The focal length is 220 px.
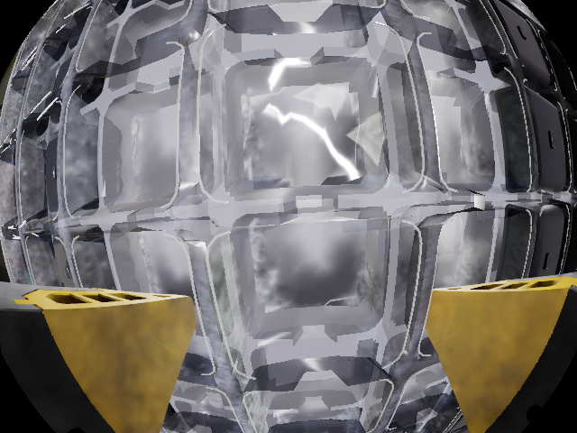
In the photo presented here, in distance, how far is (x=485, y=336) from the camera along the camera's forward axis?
39 millimetres

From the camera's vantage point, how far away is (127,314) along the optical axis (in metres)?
0.04

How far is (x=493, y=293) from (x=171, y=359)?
0.10 meters

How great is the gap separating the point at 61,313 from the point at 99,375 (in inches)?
0.67

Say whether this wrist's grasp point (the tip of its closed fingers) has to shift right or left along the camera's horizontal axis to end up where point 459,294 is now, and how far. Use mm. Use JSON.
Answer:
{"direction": "right", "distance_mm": 48}

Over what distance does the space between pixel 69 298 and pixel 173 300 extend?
0.04 metres

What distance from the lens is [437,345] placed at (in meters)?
0.06

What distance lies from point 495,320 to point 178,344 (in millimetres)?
101

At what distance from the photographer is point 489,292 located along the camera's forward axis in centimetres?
4.1

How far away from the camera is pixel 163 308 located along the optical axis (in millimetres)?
56

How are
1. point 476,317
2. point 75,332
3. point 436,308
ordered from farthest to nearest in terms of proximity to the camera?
point 436,308, point 476,317, point 75,332

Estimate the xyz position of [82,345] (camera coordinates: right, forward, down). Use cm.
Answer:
(-4.0, 2.3, 2.5)

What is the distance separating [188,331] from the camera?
70 millimetres

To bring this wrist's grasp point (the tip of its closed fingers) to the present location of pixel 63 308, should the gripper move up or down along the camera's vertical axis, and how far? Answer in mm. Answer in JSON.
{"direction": "up", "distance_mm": 20}

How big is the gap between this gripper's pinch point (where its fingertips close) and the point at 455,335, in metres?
0.05

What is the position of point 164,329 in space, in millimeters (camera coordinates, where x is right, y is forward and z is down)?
(-38, 54, 35)

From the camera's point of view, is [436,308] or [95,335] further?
[436,308]

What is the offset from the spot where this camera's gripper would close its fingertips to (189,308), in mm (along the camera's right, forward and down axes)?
(-47, -3, -1)

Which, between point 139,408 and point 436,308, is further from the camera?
point 436,308

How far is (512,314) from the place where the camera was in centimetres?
3.1

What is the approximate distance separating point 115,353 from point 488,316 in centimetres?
9.8

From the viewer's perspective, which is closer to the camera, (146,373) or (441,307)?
(146,373)

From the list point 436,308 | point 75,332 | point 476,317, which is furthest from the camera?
point 436,308

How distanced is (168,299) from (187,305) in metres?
0.01

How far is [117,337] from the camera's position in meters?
0.03

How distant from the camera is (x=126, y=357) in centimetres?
3.5

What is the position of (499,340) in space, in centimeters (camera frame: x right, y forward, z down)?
(5.8, 3.3, 3.4)
